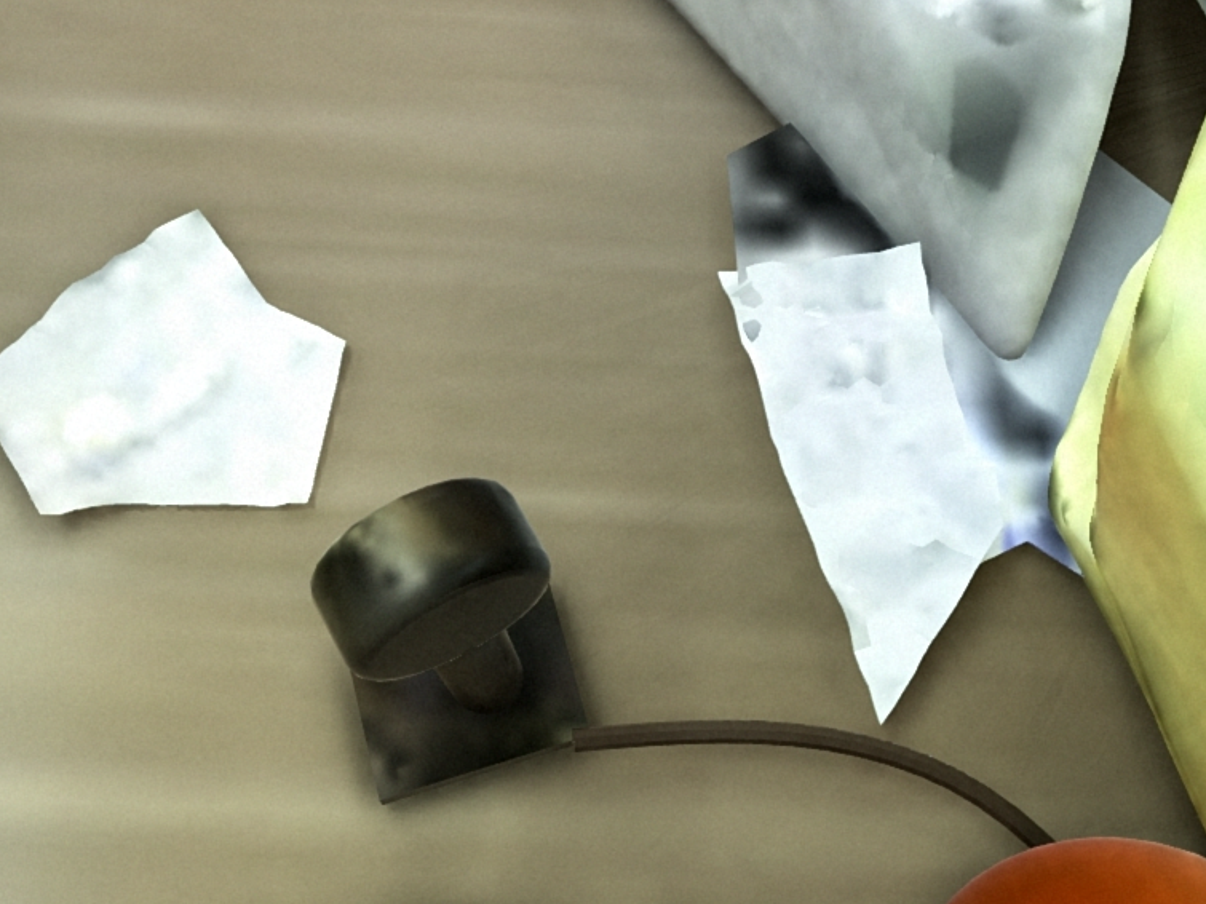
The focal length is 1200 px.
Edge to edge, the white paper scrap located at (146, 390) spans 0.073 meters.
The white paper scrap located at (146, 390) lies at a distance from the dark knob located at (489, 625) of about 0.122 meters.
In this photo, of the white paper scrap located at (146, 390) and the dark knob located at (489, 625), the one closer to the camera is the dark knob.
